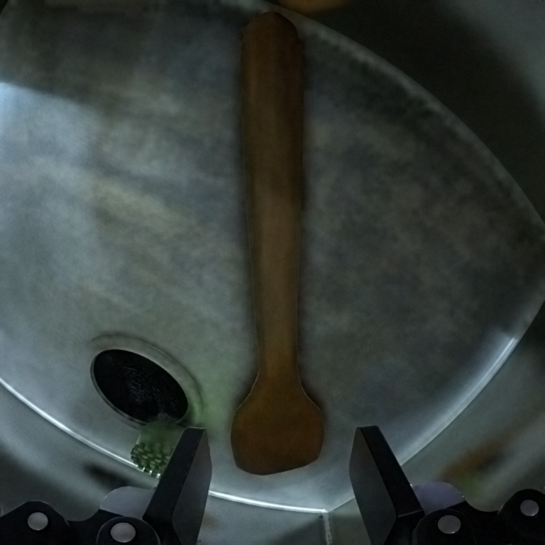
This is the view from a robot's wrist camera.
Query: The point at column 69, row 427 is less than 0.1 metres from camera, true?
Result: no
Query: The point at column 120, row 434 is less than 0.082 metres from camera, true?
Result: no
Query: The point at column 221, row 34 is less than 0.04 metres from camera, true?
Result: no
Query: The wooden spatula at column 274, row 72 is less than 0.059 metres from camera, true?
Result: no
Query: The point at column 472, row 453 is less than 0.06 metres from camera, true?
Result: no
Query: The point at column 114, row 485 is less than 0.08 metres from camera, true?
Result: no
